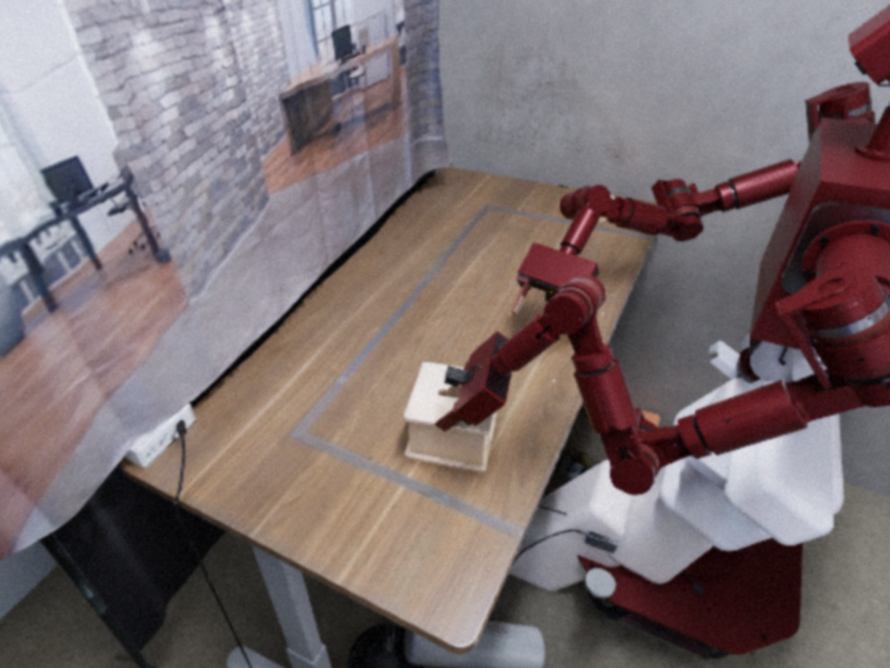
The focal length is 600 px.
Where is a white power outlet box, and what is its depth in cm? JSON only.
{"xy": [155, 440], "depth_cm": 111.5}
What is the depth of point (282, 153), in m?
1.223
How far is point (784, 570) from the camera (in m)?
1.570
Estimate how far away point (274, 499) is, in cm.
104.8
